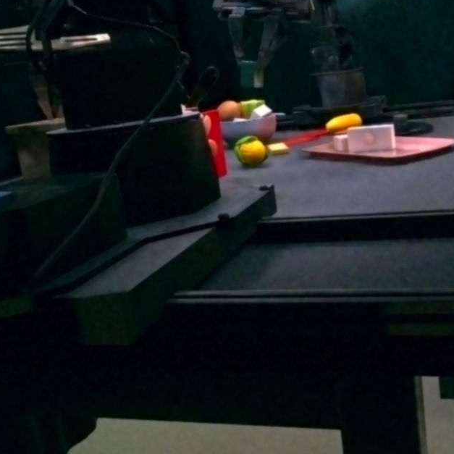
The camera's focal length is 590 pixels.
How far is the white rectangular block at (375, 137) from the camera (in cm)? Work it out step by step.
Physical span: about 7.3 cm
Endpoints: (347, 140), (394, 136)
Span in the image = sqrt((394 - 347)^2 + (140 - 136)^2) = 47 px
Depth = focal length * physical span / span in the image = 590 * 7.3 / 47 = 91.6 cm
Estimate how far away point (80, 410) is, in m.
0.44
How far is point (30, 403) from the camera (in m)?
0.45
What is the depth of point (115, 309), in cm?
31.1
